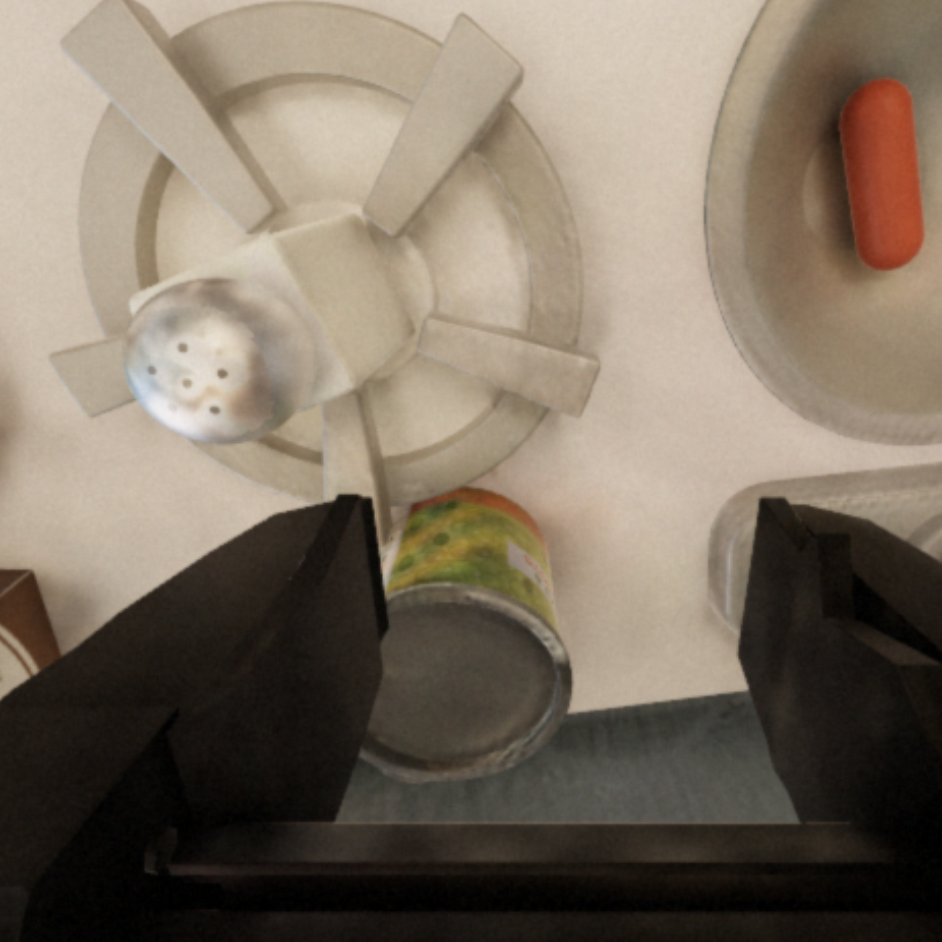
- Estimate how far the toy sausage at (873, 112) sits to the left or right of the gripper tips. [millimeters]
= right 103
- Where does the spot at (468, 308) sit, left or right, with respect to the gripper?
= left
- Need to align with the silver-capped container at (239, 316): what's my horizontal and vertical correction (millimeters)?
= left 47, then up 31
- How much should the hand move up or down, in its own frame, to line up with the toy sausage (millimeters)?
= up 78
- Suppose you drive the end effector forward by 30 mm. Would you still come up short of the silver-capped container?
= No
- What side-to-side motion aligns the claw with the spot at (308, 462) (millimeters)?
= left 75
